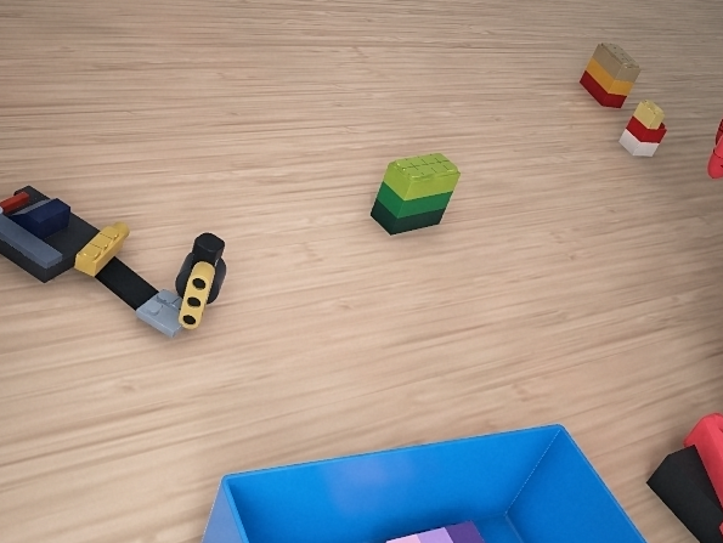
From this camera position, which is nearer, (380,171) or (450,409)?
(450,409)

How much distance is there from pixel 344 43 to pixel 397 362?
0.923ft

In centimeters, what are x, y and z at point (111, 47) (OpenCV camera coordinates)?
(-13.1, -11.7, 45.4)

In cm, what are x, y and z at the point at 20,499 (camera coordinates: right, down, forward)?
(-9.4, 6.3, 23.8)

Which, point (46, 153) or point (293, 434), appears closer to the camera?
point (293, 434)

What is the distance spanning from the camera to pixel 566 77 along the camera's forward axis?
2.007ft

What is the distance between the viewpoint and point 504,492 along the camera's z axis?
275 millimetres

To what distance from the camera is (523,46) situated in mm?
634

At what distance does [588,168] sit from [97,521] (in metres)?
0.359

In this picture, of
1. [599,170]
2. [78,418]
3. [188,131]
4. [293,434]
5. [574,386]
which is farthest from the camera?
[599,170]

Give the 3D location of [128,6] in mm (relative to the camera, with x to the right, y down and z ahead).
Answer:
(-133, -152, 498)

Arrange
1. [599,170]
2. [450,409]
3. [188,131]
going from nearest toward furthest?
[450,409]
[188,131]
[599,170]

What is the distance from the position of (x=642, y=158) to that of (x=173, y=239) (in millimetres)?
317

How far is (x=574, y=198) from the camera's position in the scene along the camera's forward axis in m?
0.474

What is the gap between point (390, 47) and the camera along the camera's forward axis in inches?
22.13

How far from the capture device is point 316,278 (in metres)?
0.354

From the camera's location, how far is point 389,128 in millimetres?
475

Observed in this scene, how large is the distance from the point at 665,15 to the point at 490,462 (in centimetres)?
66.0

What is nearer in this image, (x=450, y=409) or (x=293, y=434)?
(x=293, y=434)

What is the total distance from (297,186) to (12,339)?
16.0 centimetres

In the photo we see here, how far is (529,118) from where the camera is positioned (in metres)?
0.539

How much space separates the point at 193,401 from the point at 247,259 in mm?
82

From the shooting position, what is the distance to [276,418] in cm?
28.9
